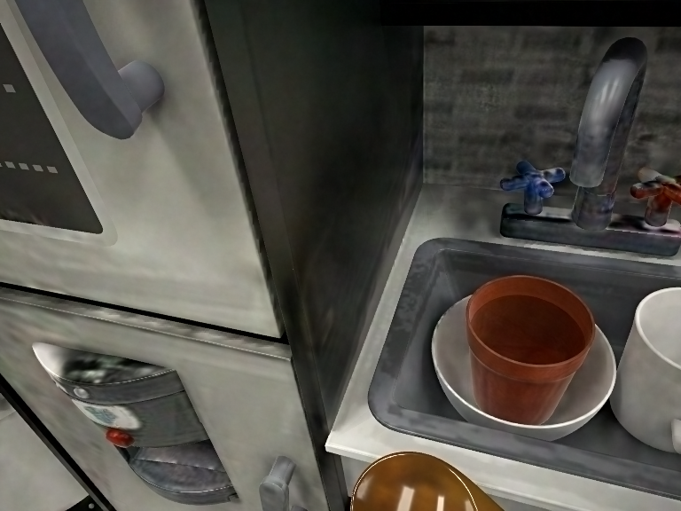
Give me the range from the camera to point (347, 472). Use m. 0.363 meters.
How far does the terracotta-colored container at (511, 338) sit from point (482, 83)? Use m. 0.204 meters.
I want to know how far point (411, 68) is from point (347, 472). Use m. 0.293 meters.
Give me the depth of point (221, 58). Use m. 0.173 meters.
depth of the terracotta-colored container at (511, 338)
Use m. 0.382 meters.
